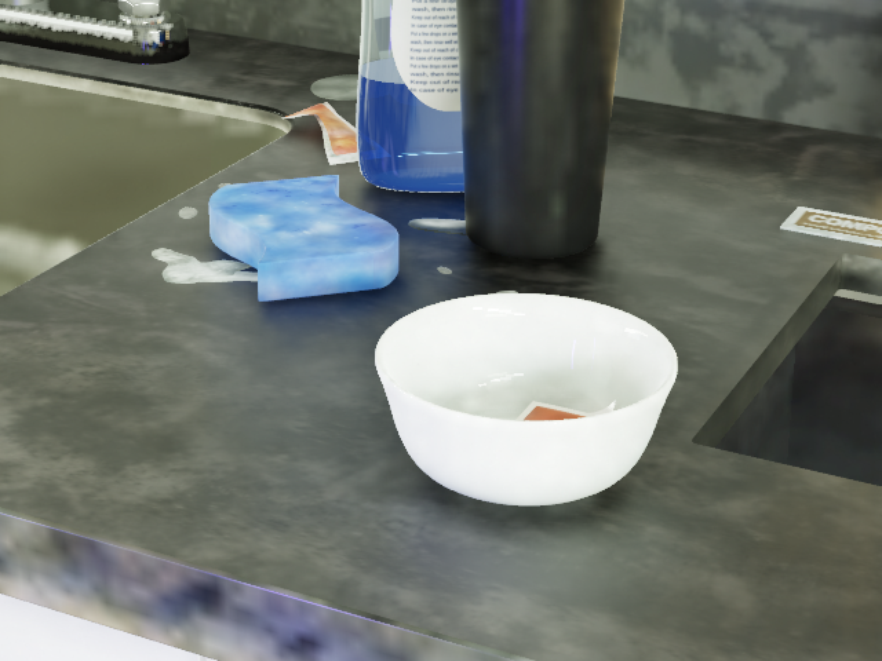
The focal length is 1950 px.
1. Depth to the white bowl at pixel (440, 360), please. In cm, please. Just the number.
81.1
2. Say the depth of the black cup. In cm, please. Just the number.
95.9
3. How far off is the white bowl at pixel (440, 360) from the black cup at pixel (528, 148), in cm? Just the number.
18.5
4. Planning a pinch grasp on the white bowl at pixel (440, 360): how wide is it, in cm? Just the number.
10.5
